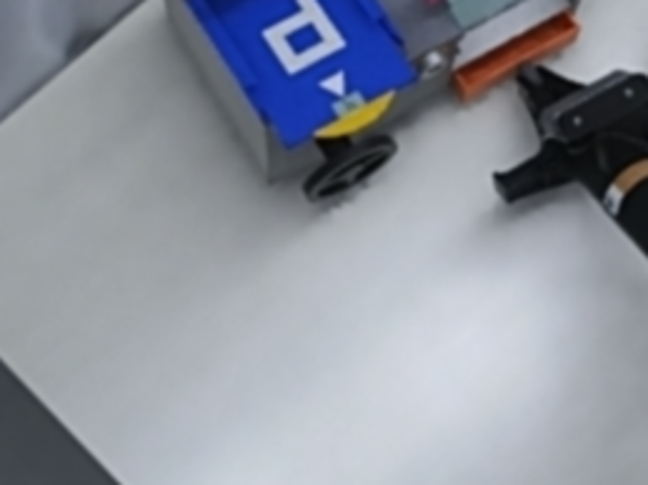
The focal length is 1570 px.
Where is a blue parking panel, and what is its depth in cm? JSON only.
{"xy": [351, 53], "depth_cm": 112.7}
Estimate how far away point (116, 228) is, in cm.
122.0
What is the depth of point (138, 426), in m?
1.172
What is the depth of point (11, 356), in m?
1.179
